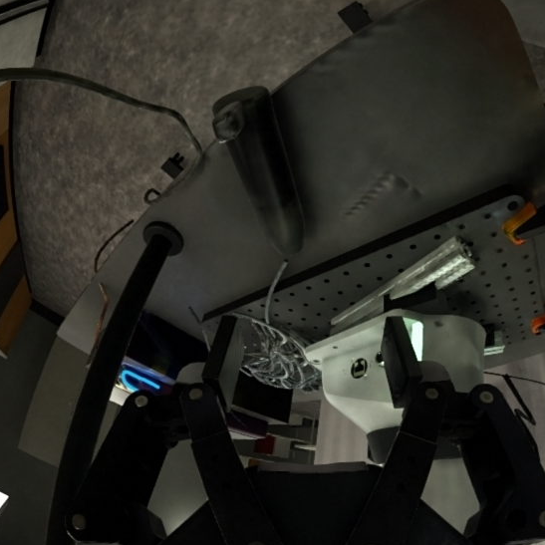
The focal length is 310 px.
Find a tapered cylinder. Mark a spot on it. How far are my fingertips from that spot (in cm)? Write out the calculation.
Where the fingertips would meet: at (313, 324), depth ≈ 14.4 cm
Tapered cylinder: at (253, 156), depth ≈ 19.8 cm
Ahead = object depth − fingertip depth = 19.8 − 14.4 = 5.4 cm
Right of the fingertips ≈ -4.1 cm
Down from the fingertips ≈ -10.1 cm
Total distance = √(ahead² + right² + down²) = √(5.4² + (-4.1)² + (-10.1)²) = 12.2 cm
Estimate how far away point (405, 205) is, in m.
0.264
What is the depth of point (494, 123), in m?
0.189
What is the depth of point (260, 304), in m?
0.387
